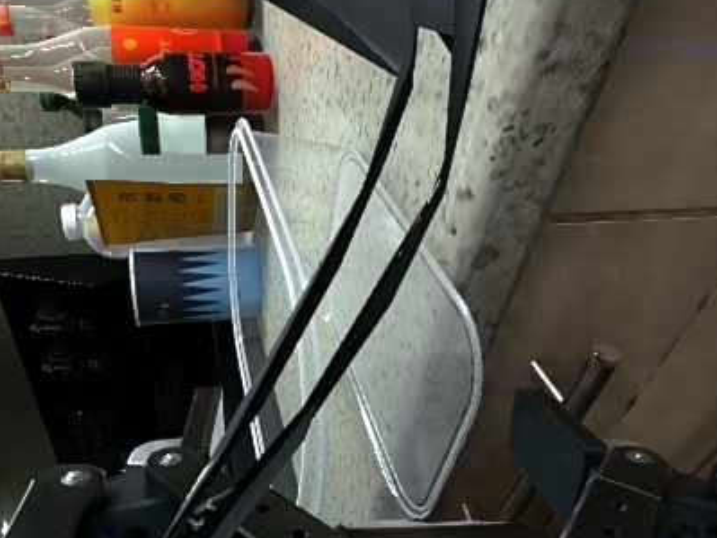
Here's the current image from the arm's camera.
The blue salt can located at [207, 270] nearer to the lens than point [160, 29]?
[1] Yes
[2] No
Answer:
2
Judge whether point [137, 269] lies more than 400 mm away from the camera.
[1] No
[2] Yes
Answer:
2
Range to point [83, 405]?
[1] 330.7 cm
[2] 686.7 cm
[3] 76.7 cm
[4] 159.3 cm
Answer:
3
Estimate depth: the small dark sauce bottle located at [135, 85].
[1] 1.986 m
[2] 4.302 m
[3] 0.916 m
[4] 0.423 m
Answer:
4
